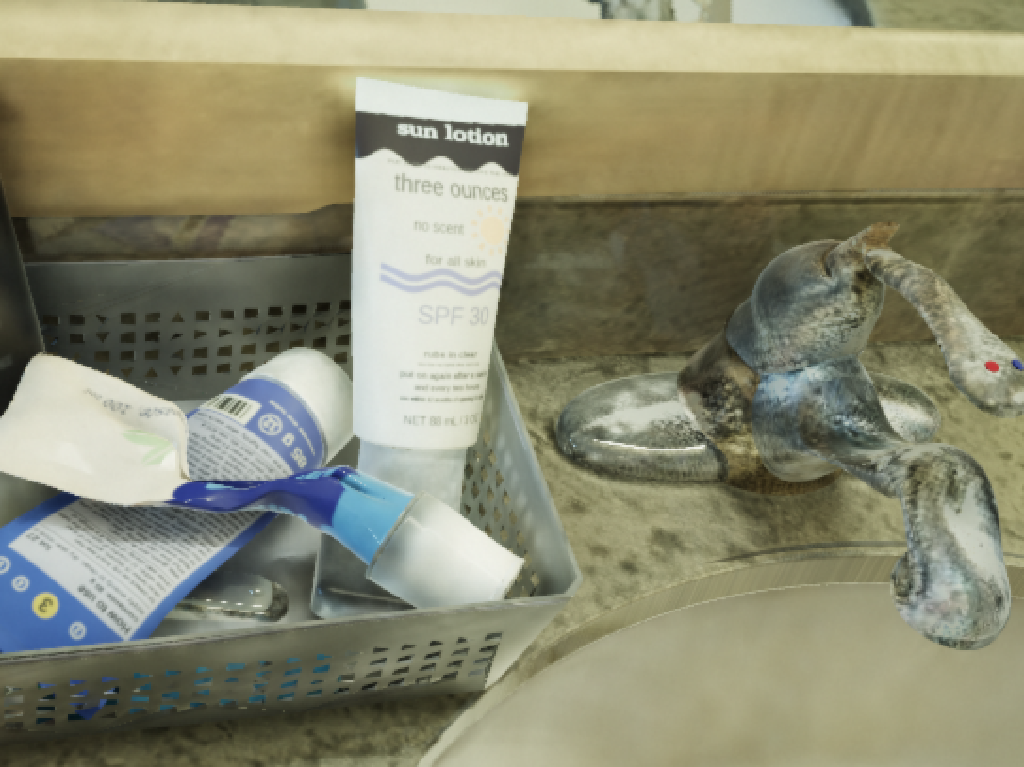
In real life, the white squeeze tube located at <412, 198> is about 115mm long.
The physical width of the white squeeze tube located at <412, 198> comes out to 49mm.
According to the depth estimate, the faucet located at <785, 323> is 524mm from the camera.
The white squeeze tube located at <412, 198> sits 482mm from the camera.
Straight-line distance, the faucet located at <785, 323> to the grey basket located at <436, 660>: 171mm.
